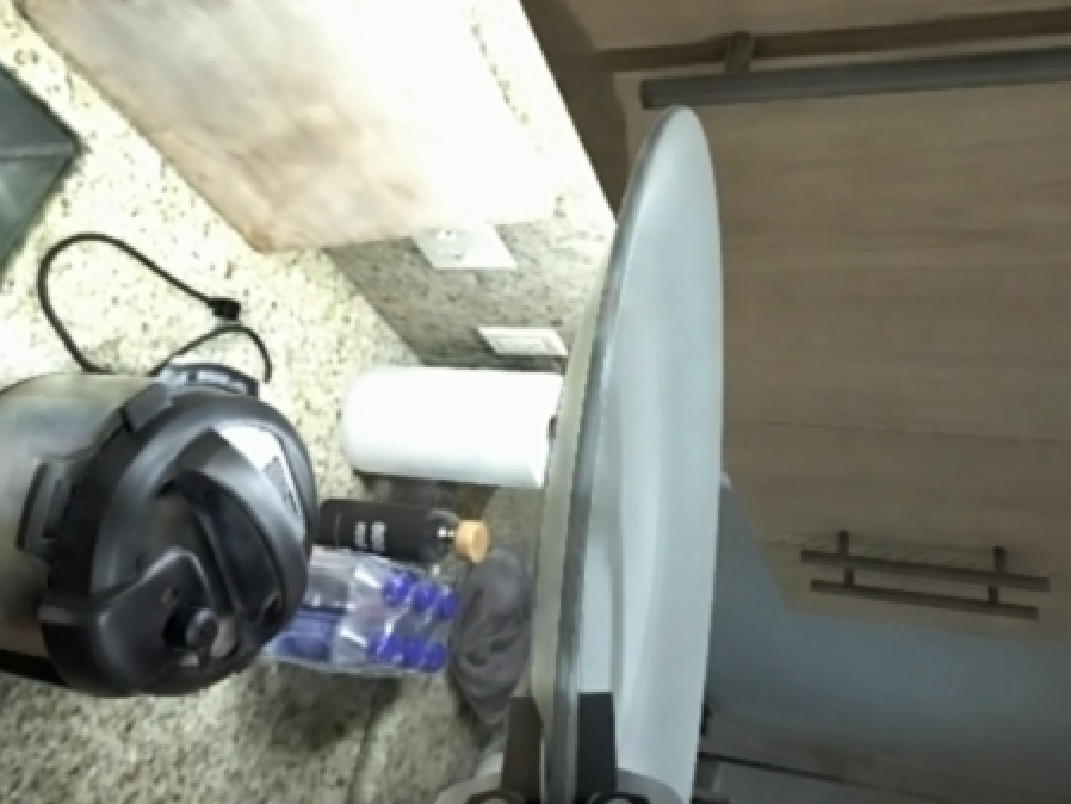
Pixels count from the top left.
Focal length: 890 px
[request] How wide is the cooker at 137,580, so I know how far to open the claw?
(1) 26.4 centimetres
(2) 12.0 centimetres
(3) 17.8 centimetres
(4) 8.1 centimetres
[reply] (3) 17.8 centimetres
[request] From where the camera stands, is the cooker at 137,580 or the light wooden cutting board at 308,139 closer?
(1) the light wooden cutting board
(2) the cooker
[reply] (2) the cooker
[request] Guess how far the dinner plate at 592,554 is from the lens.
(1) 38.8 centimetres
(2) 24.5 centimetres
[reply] (2) 24.5 centimetres
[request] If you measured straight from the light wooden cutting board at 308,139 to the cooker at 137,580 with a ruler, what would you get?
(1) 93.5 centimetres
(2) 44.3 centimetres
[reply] (2) 44.3 centimetres
